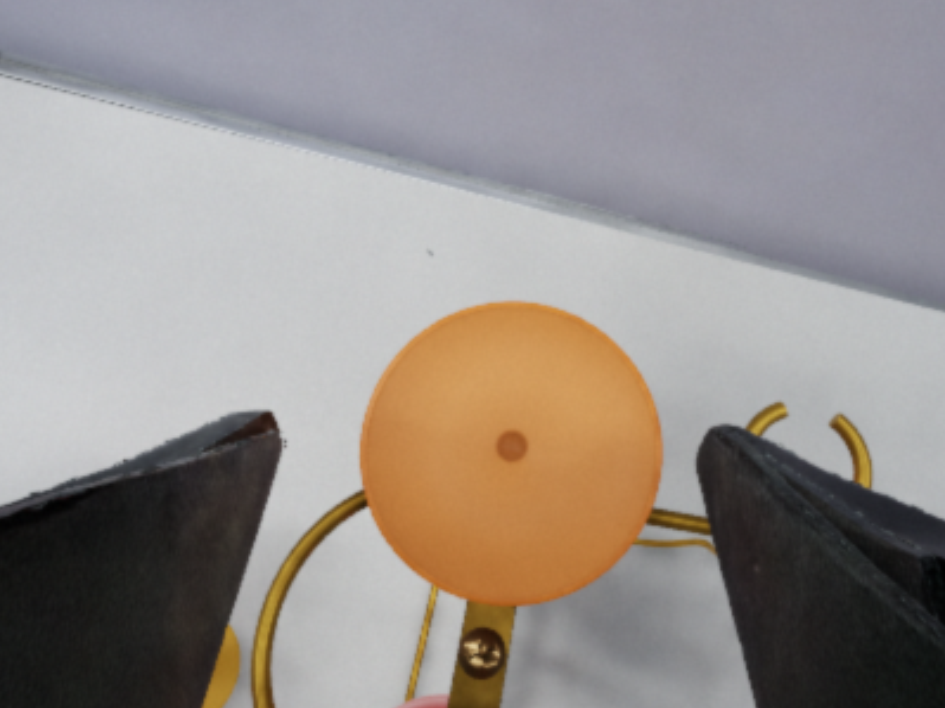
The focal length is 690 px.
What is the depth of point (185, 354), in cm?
54.4
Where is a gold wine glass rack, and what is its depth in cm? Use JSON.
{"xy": [264, 659], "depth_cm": 15.8}
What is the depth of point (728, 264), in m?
0.588
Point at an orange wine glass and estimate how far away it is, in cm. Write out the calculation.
Position in the image: (510, 434)
Endpoints: (403, 561), (619, 345)
Apparent size = √((619 − 403)² + (561 − 345)²) = 305 px
True size ≈ 7.5 cm
Depth = focal length × true size ÷ apparent size = 690 × 7.5 ÷ 305 = 17.0 cm
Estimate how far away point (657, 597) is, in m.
0.477
